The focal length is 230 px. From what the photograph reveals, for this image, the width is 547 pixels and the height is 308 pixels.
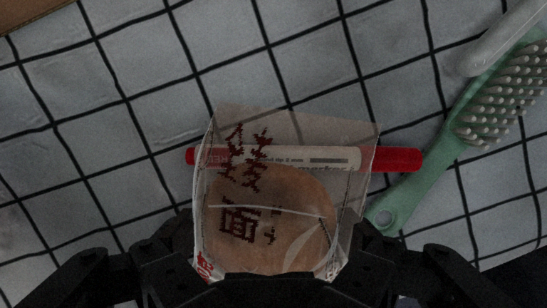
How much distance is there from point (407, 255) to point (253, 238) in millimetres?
67

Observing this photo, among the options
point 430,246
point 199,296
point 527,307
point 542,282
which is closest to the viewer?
point 199,296

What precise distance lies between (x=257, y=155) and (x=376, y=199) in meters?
0.095

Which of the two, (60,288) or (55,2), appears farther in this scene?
(55,2)

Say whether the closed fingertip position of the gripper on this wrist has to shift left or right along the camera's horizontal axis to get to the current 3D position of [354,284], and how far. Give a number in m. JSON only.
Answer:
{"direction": "right", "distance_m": 0.027}

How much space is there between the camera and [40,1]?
124mm

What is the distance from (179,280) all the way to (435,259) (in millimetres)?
90

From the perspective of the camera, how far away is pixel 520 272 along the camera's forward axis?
0.328 m

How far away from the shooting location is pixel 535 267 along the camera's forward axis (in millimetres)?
302

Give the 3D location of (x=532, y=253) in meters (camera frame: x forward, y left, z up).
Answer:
(0.298, -0.333, -0.128)

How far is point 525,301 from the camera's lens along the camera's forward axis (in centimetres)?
33.7

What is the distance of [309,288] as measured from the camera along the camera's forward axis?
0.241ft

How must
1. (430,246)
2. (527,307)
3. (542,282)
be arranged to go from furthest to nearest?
(527,307) > (542,282) > (430,246)

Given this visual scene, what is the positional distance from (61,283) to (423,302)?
13.0cm

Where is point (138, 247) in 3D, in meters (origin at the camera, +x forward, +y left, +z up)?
(0.093, 0.054, -0.038)

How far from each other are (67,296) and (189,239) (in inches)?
2.38

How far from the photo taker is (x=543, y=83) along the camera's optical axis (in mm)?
134

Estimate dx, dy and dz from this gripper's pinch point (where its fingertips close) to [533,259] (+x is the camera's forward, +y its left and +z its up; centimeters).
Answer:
(15.2, -34.0, -9.6)

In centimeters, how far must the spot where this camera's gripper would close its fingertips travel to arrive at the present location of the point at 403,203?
9.2

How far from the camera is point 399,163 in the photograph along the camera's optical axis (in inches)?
5.48

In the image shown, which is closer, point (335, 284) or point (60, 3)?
point (335, 284)

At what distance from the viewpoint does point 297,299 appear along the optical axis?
0.227 feet

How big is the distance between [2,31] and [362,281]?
219 millimetres

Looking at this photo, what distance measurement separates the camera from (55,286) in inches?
2.84

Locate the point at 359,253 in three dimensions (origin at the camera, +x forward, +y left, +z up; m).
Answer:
(0.082, -0.030, -0.035)

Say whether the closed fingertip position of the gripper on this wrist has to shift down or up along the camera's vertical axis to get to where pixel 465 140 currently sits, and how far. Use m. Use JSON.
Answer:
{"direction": "up", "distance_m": 0.049}

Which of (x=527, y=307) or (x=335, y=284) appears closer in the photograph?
(x=335, y=284)
